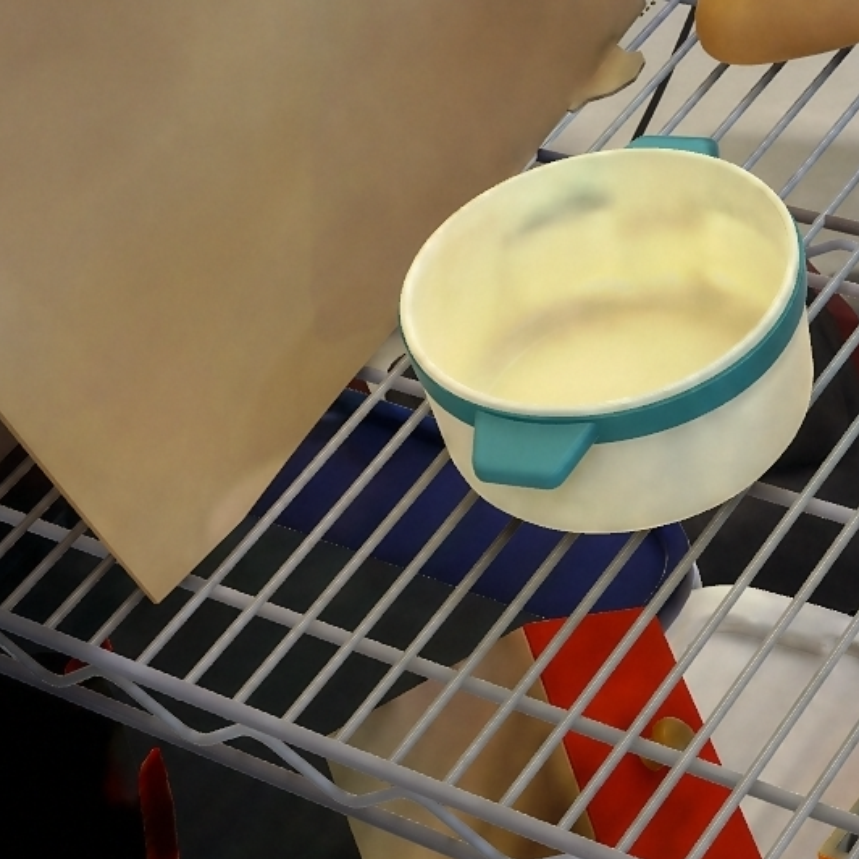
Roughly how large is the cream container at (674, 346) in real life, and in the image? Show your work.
True size: about 11.9 cm
Opposite edges: (429, 403), (807, 277)
Size in pixels = sqrt((807 - 429)^2 + (403 - 277)^2) = 398 px
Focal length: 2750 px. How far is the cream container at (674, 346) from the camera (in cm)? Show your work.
Depth = focal length * true size / size in pixels = 2750 * 11.9 / 398 = 82.2 cm
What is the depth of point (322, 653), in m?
1.39
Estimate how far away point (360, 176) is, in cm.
94.1
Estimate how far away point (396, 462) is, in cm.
149.9
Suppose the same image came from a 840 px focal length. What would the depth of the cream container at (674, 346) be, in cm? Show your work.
Depth = focal length * true size / size in pixels = 840 * 11.9 / 398 = 25.1 cm
